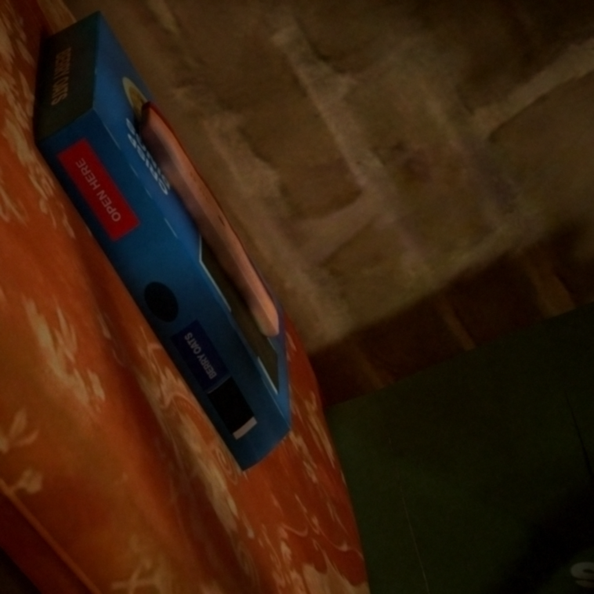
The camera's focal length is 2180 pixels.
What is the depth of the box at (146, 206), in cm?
107.6
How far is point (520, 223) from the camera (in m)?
1.38
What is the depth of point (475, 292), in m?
1.40
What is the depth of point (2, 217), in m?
0.87
